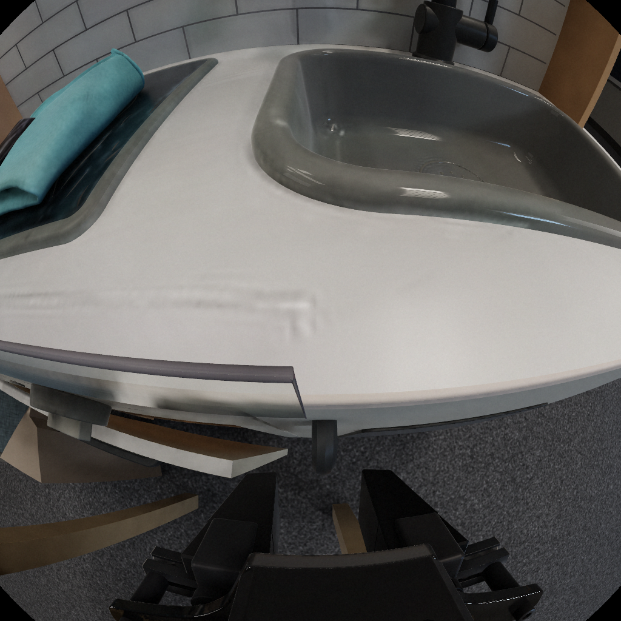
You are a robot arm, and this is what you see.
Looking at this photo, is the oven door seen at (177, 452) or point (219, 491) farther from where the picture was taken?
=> point (219, 491)
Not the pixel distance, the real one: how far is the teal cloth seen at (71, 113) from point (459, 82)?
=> 24.9 centimeters
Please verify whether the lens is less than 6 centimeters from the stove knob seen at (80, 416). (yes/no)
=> no
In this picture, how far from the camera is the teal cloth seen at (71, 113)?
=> 7.3 centimeters
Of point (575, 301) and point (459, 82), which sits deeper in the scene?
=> point (459, 82)
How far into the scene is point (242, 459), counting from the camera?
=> 14.8 centimeters
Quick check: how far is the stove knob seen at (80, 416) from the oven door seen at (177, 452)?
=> 5.9 centimeters
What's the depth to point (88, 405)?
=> 9.1 centimeters
